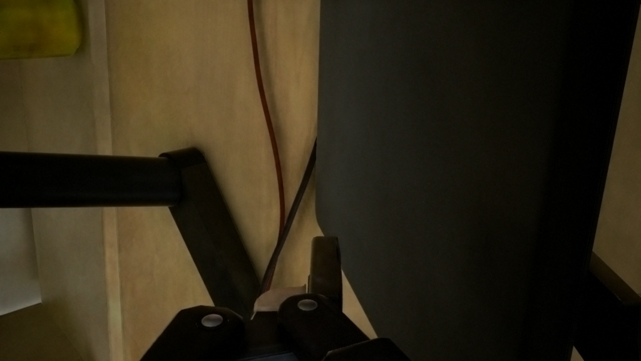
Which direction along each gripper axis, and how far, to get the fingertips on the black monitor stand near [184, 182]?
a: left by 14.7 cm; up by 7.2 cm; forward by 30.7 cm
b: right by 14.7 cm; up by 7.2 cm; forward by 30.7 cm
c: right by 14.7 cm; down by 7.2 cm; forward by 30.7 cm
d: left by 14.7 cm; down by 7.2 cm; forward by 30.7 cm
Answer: d: left by 14.7 cm; down by 7.2 cm; forward by 30.7 cm
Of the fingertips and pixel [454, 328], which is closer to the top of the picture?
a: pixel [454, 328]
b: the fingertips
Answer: b: the fingertips
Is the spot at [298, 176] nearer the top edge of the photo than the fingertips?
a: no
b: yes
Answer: b: yes
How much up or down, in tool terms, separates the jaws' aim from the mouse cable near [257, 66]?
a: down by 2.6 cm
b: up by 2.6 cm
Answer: b: up by 2.6 cm
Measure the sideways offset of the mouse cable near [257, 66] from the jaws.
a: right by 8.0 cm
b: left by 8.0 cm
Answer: b: left by 8.0 cm
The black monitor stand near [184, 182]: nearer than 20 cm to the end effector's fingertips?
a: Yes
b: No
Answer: b: No
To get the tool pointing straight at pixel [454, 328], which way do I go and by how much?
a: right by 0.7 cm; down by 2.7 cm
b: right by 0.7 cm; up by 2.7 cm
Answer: a: right by 0.7 cm; down by 2.7 cm
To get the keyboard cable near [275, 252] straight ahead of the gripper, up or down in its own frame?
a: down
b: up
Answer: a: down
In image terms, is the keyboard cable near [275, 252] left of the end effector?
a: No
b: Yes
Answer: b: Yes
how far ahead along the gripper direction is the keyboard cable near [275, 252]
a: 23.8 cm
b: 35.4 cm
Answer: a: 23.8 cm
